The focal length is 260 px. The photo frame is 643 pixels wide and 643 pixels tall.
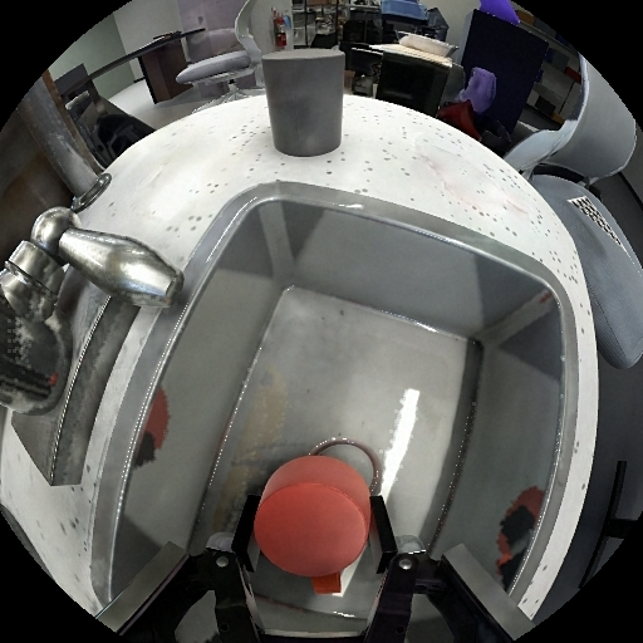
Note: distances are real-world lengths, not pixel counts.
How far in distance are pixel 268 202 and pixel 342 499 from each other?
131 mm

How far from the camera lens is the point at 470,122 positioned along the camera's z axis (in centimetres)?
44.8

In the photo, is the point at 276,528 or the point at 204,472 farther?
the point at 204,472

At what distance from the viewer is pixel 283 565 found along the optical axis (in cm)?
6.9

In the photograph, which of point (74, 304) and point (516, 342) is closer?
point (74, 304)

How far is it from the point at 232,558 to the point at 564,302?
0.610 feet

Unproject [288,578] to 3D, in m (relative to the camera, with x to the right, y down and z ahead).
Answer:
(-0.020, 0.154, 0.098)

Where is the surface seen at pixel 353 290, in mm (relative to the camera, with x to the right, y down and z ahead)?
(20, -19, 156)

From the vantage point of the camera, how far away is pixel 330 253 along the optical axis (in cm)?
13.3

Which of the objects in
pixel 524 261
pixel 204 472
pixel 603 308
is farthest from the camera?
pixel 603 308

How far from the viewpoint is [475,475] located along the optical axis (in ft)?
0.353

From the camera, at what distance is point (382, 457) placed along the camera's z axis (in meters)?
0.130

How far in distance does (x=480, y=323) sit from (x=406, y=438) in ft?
0.274

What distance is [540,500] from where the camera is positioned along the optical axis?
58 millimetres

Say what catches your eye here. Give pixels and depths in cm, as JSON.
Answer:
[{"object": "white bowl", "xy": [402, 43], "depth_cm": 44.6}, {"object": "tap lever", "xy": [112, 256], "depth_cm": 5.7}, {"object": "chair", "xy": [245, 60], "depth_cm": 79.9}, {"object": "dark grey cylinder", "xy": [300, 92], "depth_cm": 8.8}, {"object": "calibration chart", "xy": [592, 212], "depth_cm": 30.2}]

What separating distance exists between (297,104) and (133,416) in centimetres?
15.4

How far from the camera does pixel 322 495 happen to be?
0.269ft

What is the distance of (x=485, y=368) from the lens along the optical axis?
14.2 centimetres
